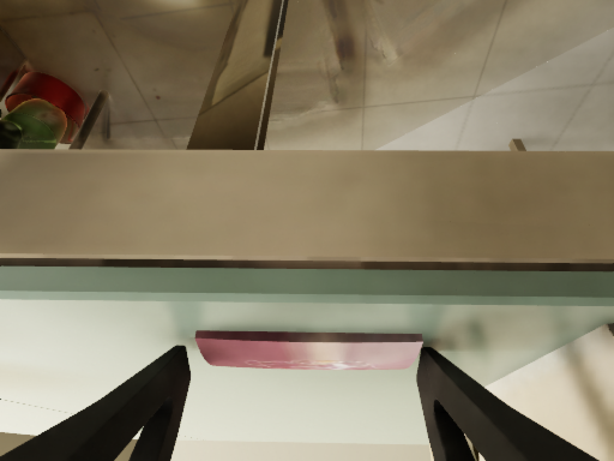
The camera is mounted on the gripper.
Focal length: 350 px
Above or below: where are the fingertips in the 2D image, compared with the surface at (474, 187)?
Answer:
Below.
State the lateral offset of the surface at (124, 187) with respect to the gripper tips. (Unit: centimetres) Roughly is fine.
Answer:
Left by 5cm.
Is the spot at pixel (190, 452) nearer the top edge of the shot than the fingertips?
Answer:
No.
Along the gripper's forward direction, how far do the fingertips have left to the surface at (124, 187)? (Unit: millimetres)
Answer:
~14mm.
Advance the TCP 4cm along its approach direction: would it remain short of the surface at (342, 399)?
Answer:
Yes.
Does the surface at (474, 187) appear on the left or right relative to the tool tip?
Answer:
Right.
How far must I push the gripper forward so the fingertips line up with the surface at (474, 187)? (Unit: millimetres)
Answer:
~13mm.
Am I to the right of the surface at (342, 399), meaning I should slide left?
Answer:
No.
